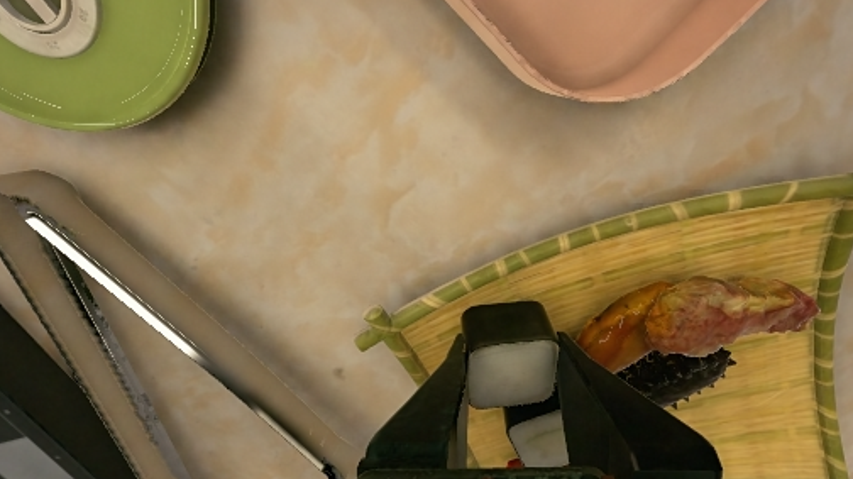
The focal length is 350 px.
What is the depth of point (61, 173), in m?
0.155
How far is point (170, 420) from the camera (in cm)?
21.2
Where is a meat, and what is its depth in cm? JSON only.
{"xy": [699, 303], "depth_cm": 13.6}
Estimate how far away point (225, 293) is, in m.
0.180
